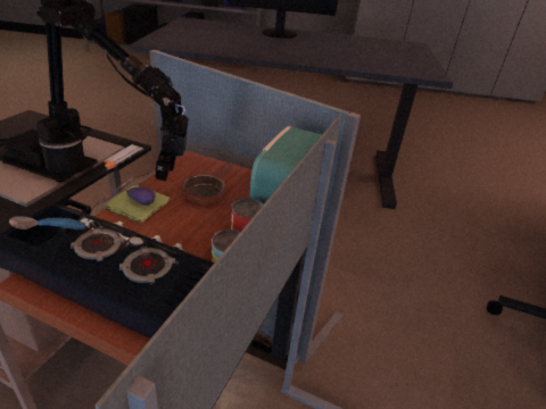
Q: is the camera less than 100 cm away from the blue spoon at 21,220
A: Yes.
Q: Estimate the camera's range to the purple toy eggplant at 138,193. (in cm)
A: 89
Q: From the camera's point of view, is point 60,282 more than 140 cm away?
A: No.
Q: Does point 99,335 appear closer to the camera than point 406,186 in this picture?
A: Yes.
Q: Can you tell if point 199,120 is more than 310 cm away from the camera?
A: No.
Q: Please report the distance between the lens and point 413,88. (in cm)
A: 221
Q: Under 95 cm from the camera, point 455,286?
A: No.
